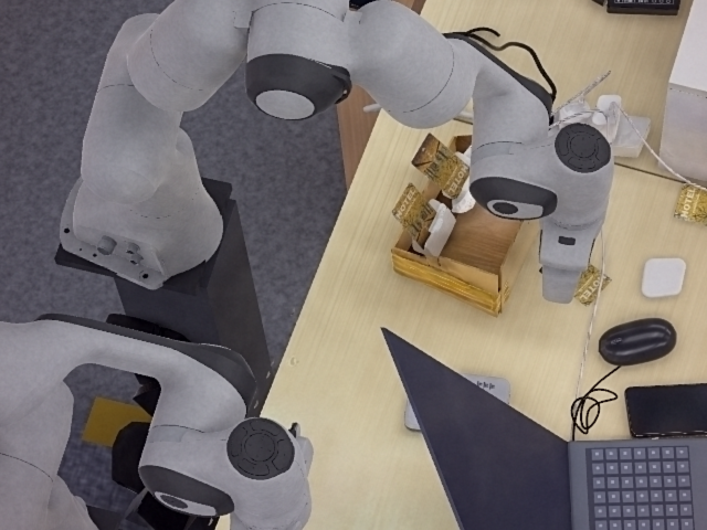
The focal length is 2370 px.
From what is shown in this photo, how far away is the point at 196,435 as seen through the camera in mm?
2520

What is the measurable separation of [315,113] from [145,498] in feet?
3.356

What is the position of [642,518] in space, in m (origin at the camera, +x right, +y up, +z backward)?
(0.370, -0.325, -3.034)

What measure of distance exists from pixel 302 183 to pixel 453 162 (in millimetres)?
934

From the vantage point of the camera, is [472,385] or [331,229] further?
[331,229]

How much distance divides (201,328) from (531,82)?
66.7 cm

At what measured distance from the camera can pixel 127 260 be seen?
323.5 cm

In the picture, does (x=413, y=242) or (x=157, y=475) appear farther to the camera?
(x=413, y=242)

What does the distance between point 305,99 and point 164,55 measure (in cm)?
19.8

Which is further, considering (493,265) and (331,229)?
(331,229)

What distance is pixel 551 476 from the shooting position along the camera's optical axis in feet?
9.893

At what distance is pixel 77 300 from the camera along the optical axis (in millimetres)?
4060

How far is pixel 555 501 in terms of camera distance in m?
2.998

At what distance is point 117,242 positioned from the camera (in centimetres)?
320.1

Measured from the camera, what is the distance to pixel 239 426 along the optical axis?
2496mm

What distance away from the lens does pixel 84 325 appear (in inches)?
99.36

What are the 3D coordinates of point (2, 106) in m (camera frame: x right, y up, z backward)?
(-0.627, 0.284, -4.239)
